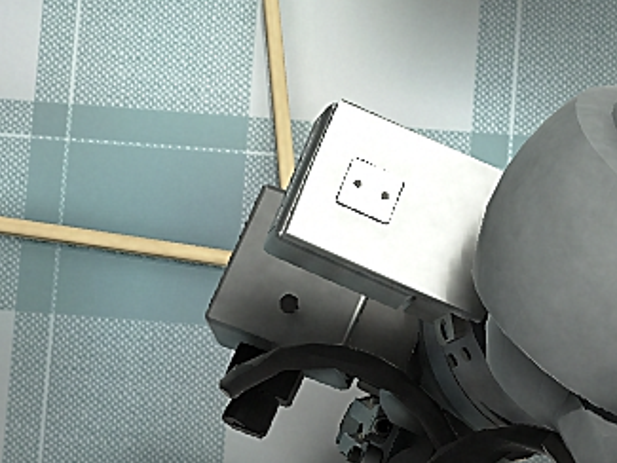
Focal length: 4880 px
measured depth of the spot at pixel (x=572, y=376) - 126 cm
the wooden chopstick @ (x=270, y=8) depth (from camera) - 165 cm
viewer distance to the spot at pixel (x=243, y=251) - 144 cm
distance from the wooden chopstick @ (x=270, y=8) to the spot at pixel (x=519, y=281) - 40 cm
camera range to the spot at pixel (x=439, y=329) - 134 cm
